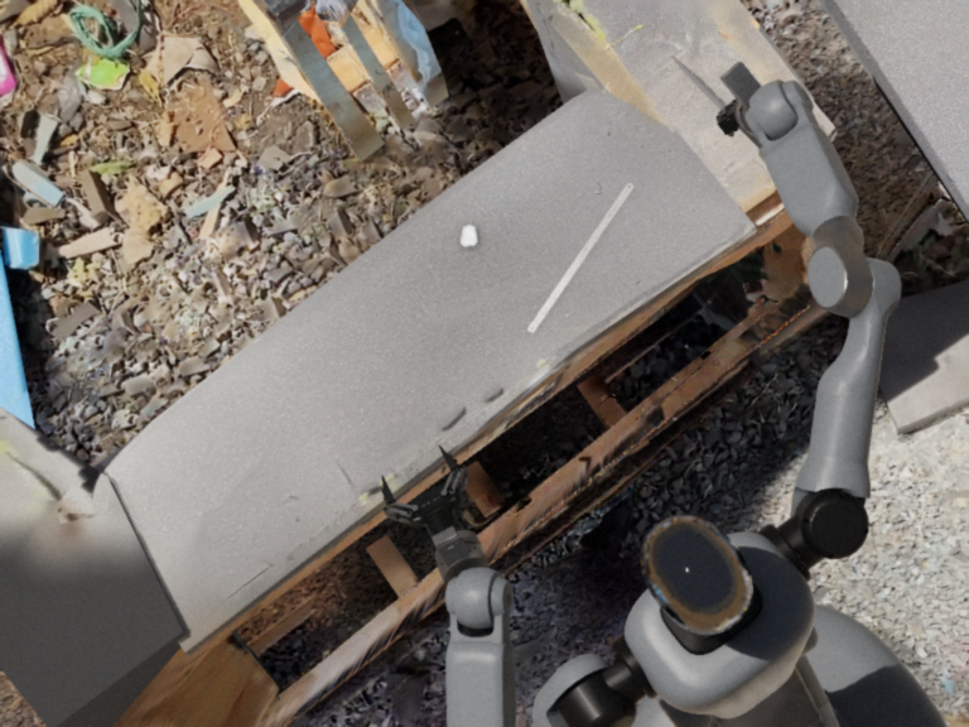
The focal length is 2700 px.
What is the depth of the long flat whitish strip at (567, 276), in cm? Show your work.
Physical size ≈ 30.6 cm
Opposite edges: (529, 331), (632, 183)
Size in pixels = √((632 − 529)² + (331 − 183)²) = 180 px
Distance = focal length × physical size ÷ size in pixels = 2700 × 30.6 ÷ 180 = 459.0 cm
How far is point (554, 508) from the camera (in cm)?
514.8
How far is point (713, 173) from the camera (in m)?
4.509
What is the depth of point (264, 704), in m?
5.007
